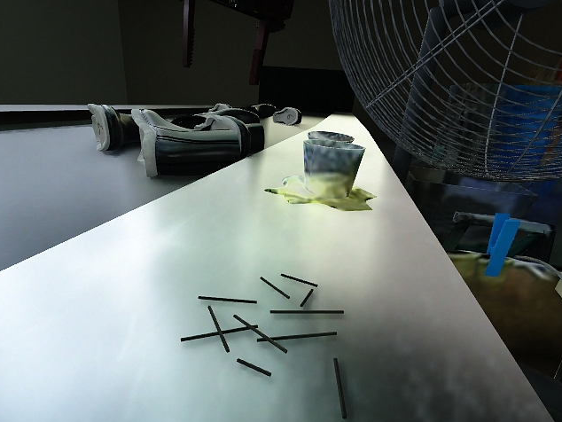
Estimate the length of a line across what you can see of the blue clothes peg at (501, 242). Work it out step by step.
Actual size: about 6.3 cm
Edges: (494, 276), (508, 213)
Apparent size = sqrt((508 - 494)^2 + (276 - 213)^2) = 65 px
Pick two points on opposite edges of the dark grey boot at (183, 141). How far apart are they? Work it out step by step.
Actual size: about 14.1 cm
Edges: (140, 143), (238, 139)
Apparent size = sqrt((238 - 140)^2 + (143 - 139)^2) = 98 px
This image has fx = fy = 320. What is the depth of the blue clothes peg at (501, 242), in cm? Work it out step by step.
Depth = focal length * actual size / apparent size = 320 * 6.3 / 65 = 31.0 cm
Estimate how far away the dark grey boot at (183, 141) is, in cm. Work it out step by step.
Depth = focal length * actual size / apparent size = 320 * 14.1 / 98 = 46.0 cm
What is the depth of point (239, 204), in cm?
27.4
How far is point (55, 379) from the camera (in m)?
0.099
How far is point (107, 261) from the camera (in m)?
0.168
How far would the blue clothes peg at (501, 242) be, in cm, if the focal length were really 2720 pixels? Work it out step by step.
Depth = focal length * actual size / apparent size = 2720 * 6.3 / 65 = 263.6 cm
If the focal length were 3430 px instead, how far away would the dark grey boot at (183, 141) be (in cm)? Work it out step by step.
Depth = focal length * actual size / apparent size = 3430 * 14.1 / 98 = 493.5 cm
